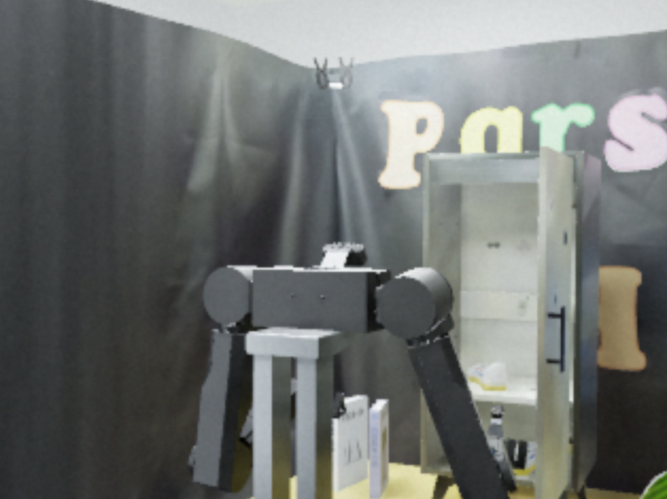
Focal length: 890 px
Out of point <202, 423> and the book at <379, 470>, the one further from the camera is the book at <379, 470>.
Straight-line distance, point <321, 497> to the book at <379, 470>: 0.8 meters.
From the lens, point <425, 177> is about 2.3 meters away.
The distance of point <425, 177> from point <268, 485> is about 0.9 meters.
When point <472, 417> and point <525, 376> are compared by camera distance, the farther is point <525, 376>.
